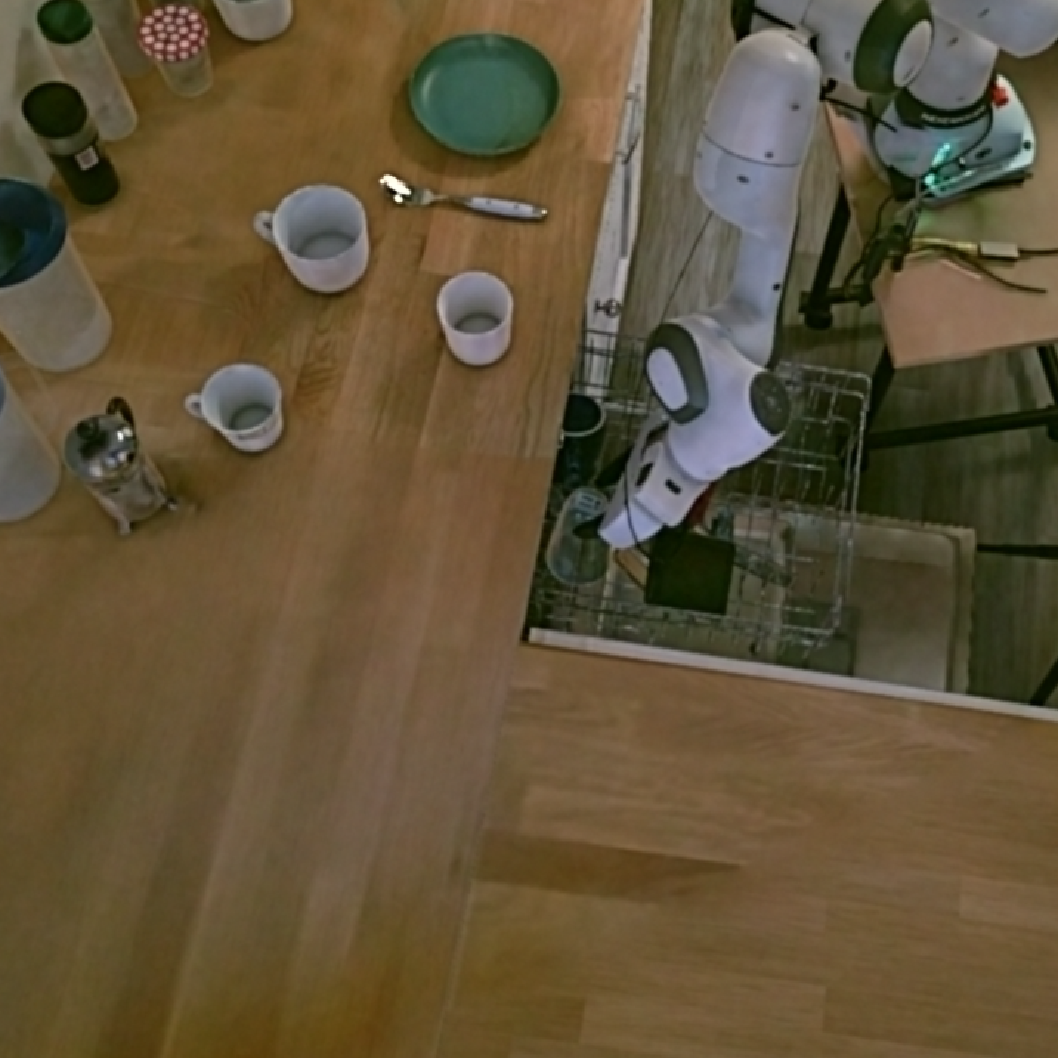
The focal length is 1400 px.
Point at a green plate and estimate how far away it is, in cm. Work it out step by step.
Location: (516, 86)
Edges: (409, 93), (559, 93)
Apparent size = 559 - 409 = 150 px
Physical size ≈ 18.8 cm
Distance = focal length * physical size / apparent size = 1400 * 18.8 / 150 = 175.5 cm
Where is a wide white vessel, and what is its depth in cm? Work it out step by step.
Location: (314, 216)
Edges: (289, 195), (360, 277)
Apparent size = sqrt((360 - 289)^2 + (277 - 195)^2) = 108 px
Physical size ≈ 12.0 cm
Distance = focal length * physical size / apparent size = 1400 * 12.0 / 108 = 155.6 cm
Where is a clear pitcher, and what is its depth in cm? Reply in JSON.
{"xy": [50, 318], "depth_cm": 147.9}
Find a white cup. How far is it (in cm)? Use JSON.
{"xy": [246, 5], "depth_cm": 172.1}
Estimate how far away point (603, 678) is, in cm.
149.0
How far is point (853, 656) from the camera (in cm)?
217.3
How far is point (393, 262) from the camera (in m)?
1.675
